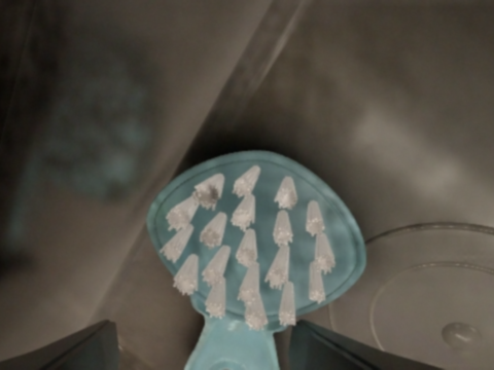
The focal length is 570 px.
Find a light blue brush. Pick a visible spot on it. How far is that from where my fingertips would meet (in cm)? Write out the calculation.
Where the fingertips would meet: at (203, 335), depth ≈ 12.4 cm
Light blue brush: at (271, 250), depth ≈ 11.5 cm
Forward = object depth - fingertip depth = 11.5 - 12.4 = -0.9 cm
Right of the fingertips ≈ 1.3 cm
Down from the fingertips ≈ -1.9 cm
Straight-line distance = √(forward² + right² + down²) = √((-0.9)² + 1.3² + (-1.9)²) = 2.5 cm
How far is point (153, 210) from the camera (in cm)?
11.9
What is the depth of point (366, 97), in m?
0.10
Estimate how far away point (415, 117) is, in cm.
10.3
